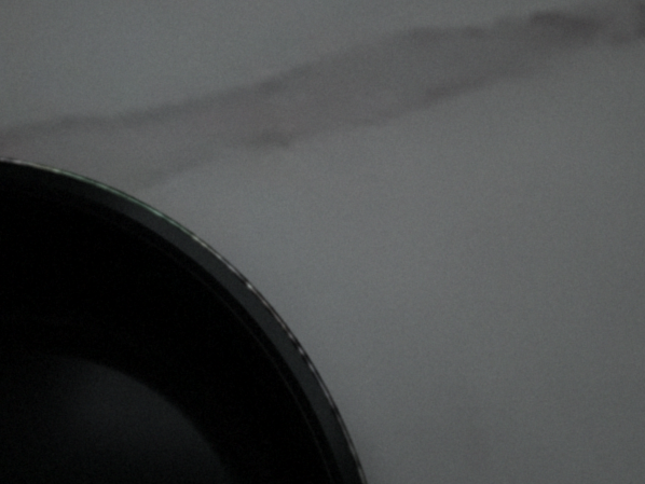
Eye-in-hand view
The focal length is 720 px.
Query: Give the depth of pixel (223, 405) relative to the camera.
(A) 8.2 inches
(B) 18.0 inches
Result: A
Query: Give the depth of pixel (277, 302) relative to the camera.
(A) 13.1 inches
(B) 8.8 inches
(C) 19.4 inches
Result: B
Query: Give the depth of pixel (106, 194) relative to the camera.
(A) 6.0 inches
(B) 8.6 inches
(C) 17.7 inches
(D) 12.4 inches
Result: A
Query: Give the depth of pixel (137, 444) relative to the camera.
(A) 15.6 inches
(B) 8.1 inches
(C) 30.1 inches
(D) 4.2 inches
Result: B
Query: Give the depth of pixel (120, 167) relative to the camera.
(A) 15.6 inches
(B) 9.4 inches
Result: B
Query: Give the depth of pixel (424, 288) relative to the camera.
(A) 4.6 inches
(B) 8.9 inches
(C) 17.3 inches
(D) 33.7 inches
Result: B
